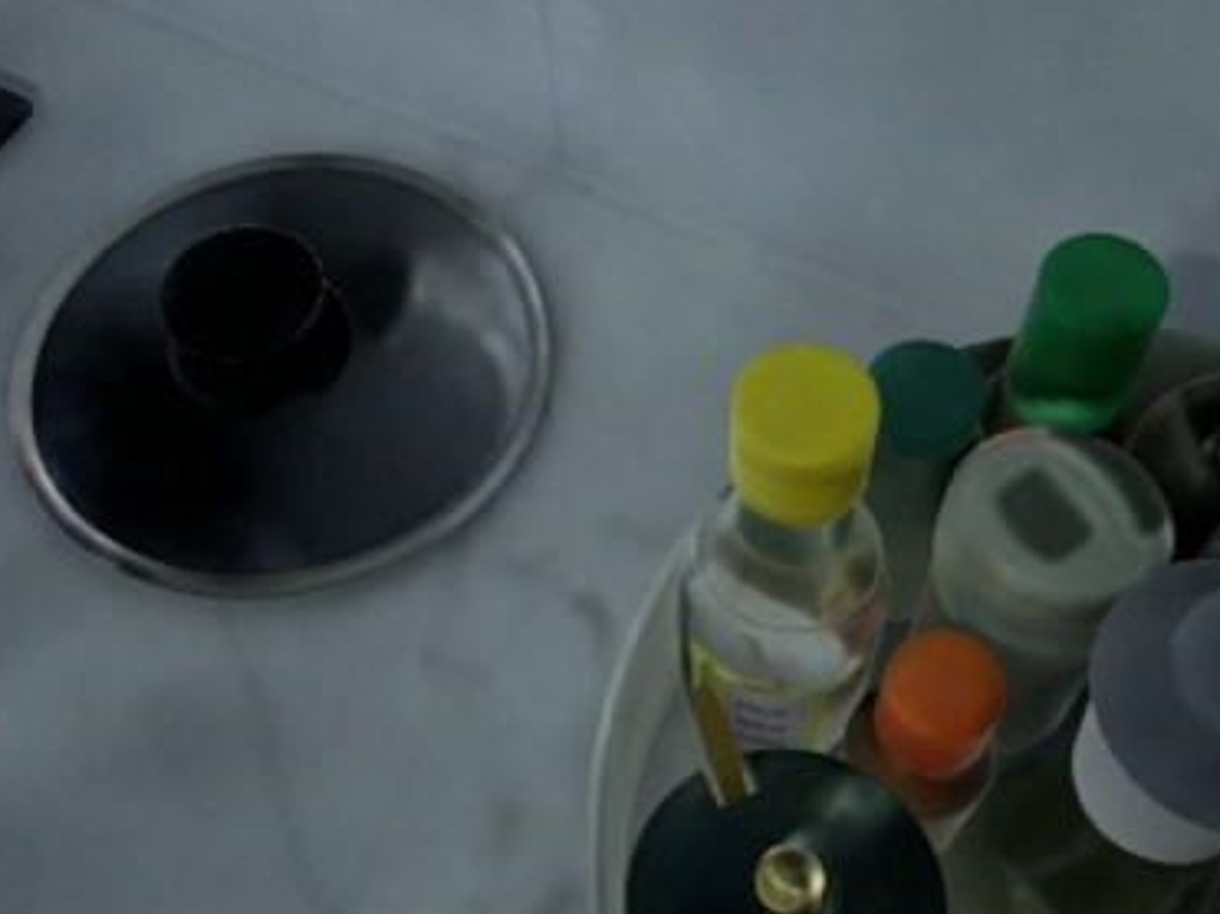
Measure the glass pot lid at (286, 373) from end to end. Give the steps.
Physical size ≈ 19.1 cm
Endpoints: (20, 463), (538, 290)
Size in pixels = √((538 − 20)² + (463 − 290)²) = 546 px
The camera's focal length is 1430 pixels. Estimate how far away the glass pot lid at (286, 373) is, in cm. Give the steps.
Distance from the camera = focal length × physical size ÷ size in pixels = 1430 × 19.1 ÷ 546 = 50.0 cm
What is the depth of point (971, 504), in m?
0.345
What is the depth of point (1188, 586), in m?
0.274
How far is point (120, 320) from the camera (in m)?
0.516
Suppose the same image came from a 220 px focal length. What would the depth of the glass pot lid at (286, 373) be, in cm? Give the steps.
Distance from the camera = focal length × physical size ÷ size in pixels = 220 × 19.1 ÷ 546 = 7.7 cm
